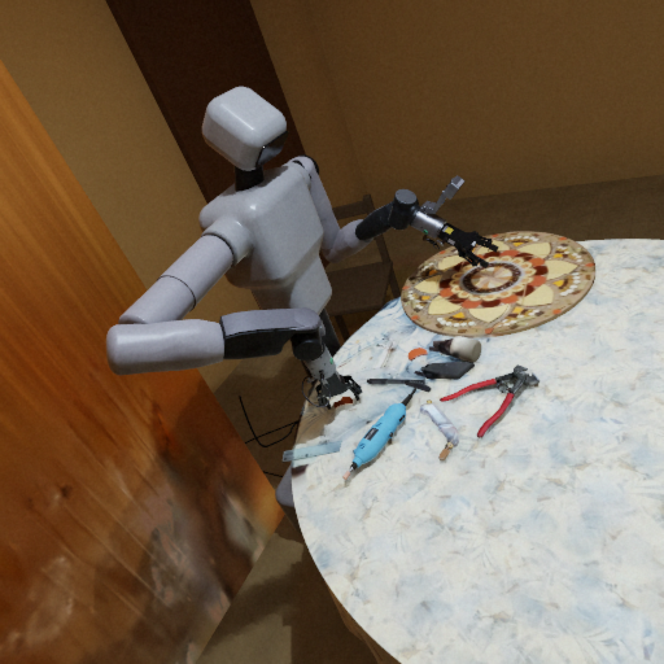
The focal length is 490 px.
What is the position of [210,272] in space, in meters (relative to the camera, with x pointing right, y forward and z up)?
(-0.248, 1.012, 0.121)

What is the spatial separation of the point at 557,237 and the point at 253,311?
99.5 cm

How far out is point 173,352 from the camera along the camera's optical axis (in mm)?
851

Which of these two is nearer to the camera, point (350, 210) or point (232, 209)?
point (232, 209)

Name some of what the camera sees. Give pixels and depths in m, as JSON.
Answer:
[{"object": "ruler", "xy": [315, 451], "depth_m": 1.097}, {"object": "red handled tile nippers", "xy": [532, 379], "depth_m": 1.032}]

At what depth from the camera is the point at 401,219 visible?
1.320 m

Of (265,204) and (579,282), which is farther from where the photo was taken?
(579,282)

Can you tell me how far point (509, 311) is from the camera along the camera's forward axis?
1.251 metres

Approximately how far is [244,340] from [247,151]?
1.421 feet

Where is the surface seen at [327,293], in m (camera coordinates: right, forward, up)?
(-0.013, 1.364, 0.106)

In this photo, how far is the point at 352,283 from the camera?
2371 mm

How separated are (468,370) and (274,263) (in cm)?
51.3

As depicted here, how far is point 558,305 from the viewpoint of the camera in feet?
3.963

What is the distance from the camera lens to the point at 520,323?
1200 millimetres

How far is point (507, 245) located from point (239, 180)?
2.748ft

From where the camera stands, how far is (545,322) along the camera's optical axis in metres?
1.182

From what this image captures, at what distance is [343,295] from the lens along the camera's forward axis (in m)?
2.309
